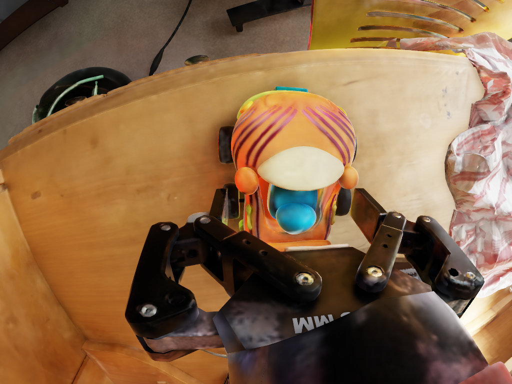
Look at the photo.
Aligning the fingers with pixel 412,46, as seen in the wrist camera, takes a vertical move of 15.6 centimetres up.
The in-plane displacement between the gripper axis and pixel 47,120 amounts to 26.0 centimetres left and 6.3 centimetres up.
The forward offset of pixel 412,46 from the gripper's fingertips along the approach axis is 16.7 centimetres.
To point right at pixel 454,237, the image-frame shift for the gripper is down.
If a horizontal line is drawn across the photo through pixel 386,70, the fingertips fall below it.
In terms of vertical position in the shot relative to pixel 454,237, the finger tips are further up.
